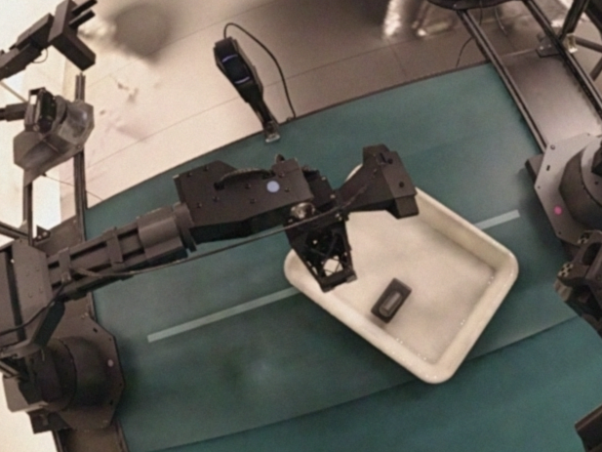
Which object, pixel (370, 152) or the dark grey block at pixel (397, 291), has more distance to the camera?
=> dark grey block at pixel (397, 291)
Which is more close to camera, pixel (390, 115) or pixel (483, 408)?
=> pixel (483, 408)
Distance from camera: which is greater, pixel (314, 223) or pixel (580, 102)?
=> pixel (580, 102)
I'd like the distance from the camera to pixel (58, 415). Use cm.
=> 65.0
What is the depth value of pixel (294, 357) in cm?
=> 61.6
